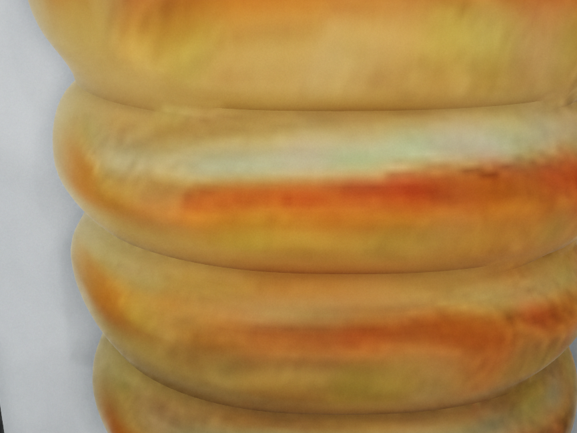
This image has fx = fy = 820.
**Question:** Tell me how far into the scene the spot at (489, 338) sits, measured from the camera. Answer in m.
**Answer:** 0.084 meters

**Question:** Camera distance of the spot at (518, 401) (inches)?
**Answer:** 3.7 inches

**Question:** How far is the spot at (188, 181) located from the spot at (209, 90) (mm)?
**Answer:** 9 millimeters

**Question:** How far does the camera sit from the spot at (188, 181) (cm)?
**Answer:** 7.9 centimeters

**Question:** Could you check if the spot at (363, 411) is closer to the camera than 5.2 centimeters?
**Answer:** Nope

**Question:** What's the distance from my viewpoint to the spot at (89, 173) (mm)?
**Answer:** 86 millimeters

